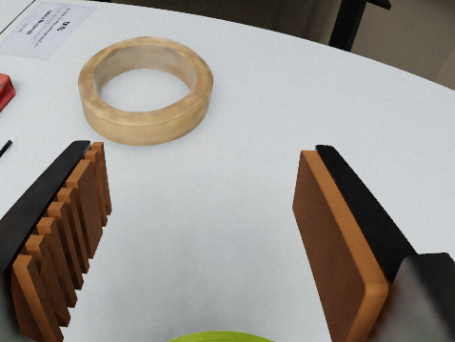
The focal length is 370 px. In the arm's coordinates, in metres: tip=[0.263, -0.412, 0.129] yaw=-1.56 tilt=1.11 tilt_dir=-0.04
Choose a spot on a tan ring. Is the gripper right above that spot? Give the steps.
Tan ring: pixel (182, 121)
Going straight down, the gripper lands at: (177, 323)
Error right in the image ≈ -0.006 m
Error up in the image ≈ 0.130 m
Image right, in the arm's axes = (cos(yaw), sin(yaw)) = (cos(-1.56), sin(-1.56)) = (0.011, -1.000)
Image up, in the arm's axes = (-sin(yaw), cos(yaw)) = (1.000, 0.011)
Move = error right · image right + error up · image up = -0.006 · (0.011, -1.000) + 0.130 · (1.000, 0.011) = (0.130, 0.007) m
Target = tip + move = (0.263, -0.412) + (0.130, 0.007) = (0.393, -0.405) m
Length of the move = √(0.130² + 0.007²) = 0.130 m
Lined up (within 0.02 m)? 0.130 ≥ 0.02, so no
